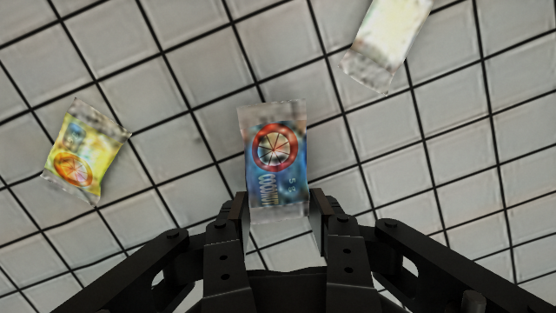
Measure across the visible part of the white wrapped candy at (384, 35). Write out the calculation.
Actual size ≈ 3.3 cm
Endpoints: (361, 23), (409, 48)
Size in the image = √((409 − 361)² + (48 − 23)²) = 54 px
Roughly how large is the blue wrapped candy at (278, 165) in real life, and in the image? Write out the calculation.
Actual size ≈ 7.1 cm
Endpoints: (270, 101), (285, 220)
Size in the image = √((285 − 270)² + (220 − 101)²) = 120 px
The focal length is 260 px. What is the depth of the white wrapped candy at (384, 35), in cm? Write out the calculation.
Depth = focal length × actual size / size in the image = 260 × 3.3 / 54 = 15.9 cm
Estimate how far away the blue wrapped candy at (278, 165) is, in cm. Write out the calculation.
Depth = focal length × actual size / size in the image = 260 × 7.1 / 120 = 15.4 cm
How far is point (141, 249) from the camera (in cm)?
9.6
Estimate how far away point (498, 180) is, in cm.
19.2
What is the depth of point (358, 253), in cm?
8.1
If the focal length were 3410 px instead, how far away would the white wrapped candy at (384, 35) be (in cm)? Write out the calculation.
Depth = focal length × actual size / size in the image = 3410 × 3.3 / 54 = 208.4 cm
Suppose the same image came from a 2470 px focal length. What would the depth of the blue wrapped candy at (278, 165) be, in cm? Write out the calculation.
Depth = focal length × actual size / size in the image = 2470 × 7.1 / 120 = 146.1 cm
